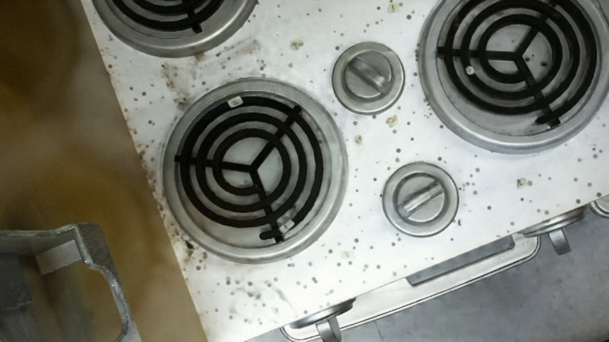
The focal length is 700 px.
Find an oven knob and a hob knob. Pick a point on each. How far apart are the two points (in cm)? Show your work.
Oven knob: pixel (331, 332), depth ≈ 52.8 cm
Hob knob: pixel (427, 202), depth ≈ 48.6 cm
Difference in the image plane ≈ 12.0 cm
Depth difference = 52.8 − 48.6 = 4.2 cm
Distance = √(difference in the image plane² + depth difference²) = √(12.0² + 4.2²) = 12.7 cm
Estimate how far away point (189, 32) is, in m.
0.522
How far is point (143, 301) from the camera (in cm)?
40.8
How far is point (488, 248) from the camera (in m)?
1.044
